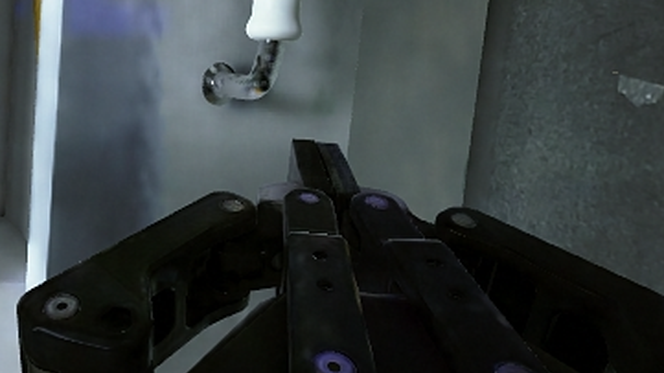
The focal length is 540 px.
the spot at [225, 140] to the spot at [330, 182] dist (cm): 5.1
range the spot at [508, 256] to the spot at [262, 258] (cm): 5.2
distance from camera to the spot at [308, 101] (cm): 21.0
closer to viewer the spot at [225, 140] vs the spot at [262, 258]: spot at [262, 258]
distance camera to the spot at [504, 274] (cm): 13.6
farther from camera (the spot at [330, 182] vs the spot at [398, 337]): spot at [330, 182]
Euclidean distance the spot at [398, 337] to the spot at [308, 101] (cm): 12.7
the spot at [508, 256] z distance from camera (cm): 12.8
